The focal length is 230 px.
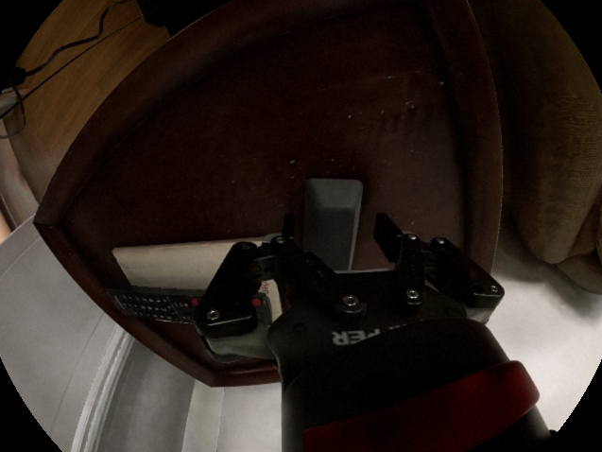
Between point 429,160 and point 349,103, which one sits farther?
point 429,160

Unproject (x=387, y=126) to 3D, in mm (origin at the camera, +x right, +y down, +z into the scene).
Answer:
(65, -75, 152)

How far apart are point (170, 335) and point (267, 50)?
0.387 m

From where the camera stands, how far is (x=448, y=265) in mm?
115

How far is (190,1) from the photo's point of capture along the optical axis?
0.906 feet

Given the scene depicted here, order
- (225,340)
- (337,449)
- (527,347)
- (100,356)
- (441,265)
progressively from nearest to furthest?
(337,449) < (225,340) < (441,265) < (527,347) < (100,356)

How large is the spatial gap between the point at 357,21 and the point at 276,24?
0.193ft

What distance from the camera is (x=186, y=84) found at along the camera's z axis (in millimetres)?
122

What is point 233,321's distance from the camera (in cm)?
7.1

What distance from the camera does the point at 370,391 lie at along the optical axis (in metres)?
0.033

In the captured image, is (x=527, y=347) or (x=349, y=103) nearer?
(x=349, y=103)

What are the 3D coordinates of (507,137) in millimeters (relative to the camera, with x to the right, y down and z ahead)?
(407, -175, 291)

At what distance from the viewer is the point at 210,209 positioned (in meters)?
0.183

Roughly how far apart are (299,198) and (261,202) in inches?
1.22

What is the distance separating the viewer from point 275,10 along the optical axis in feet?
0.301

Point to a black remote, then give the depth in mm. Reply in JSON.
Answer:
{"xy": [161, 307], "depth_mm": 203}

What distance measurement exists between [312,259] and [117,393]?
1.405 meters

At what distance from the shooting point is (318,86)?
5.37 inches
